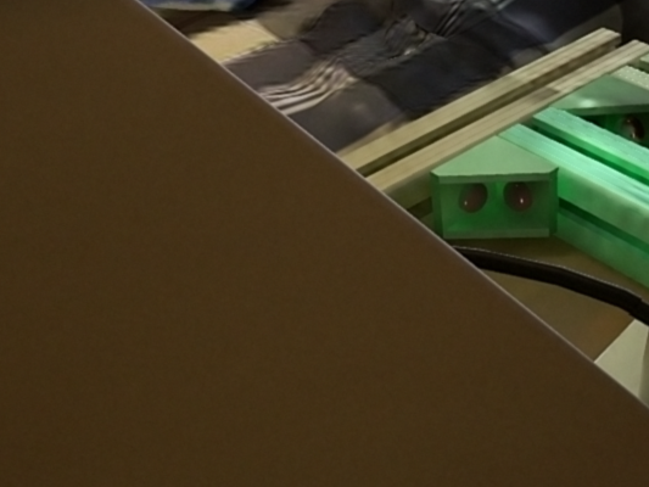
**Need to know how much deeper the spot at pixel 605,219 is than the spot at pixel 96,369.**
28.2 cm.

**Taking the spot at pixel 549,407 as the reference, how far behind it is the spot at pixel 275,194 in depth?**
4.3 cm.

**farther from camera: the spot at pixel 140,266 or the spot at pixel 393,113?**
The spot at pixel 393,113.

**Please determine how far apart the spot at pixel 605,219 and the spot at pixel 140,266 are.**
30.3 cm.

